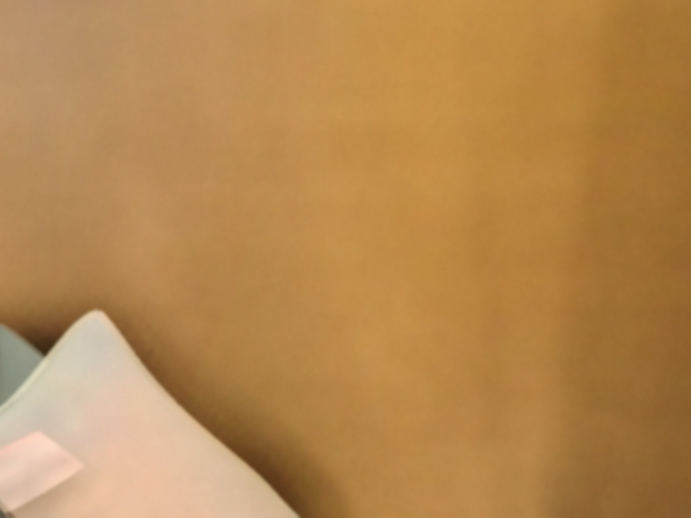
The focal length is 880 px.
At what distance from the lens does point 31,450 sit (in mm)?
111

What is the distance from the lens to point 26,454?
110mm

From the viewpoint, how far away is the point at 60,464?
0.364 feet

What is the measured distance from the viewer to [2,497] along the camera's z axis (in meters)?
0.108

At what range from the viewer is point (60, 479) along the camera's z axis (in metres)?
0.111

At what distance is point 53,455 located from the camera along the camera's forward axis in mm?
111

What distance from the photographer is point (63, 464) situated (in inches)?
4.39

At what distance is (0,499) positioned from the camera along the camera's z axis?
108 millimetres

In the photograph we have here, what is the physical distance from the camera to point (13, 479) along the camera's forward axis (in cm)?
10.9
